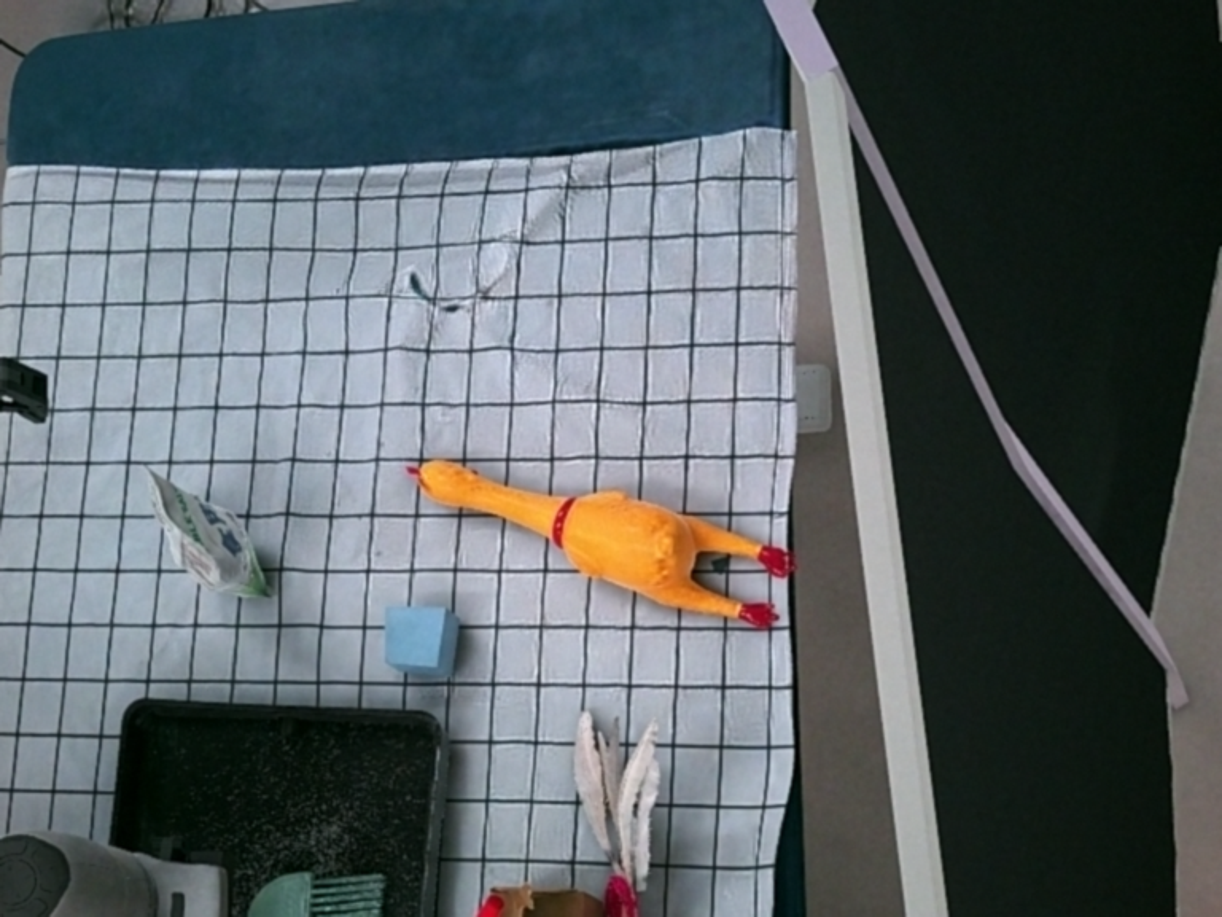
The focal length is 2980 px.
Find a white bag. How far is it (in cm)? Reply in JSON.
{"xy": [223, 545], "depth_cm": 241.3}
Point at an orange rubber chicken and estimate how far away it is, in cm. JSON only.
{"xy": [594, 521], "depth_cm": 239.5}
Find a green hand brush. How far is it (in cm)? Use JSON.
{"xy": [295, 887], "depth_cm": 241.9}
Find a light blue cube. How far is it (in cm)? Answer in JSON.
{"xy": [416, 632], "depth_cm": 241.4}
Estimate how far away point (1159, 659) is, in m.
2.751
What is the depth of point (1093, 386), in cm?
234.0
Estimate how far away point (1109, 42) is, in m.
2.084
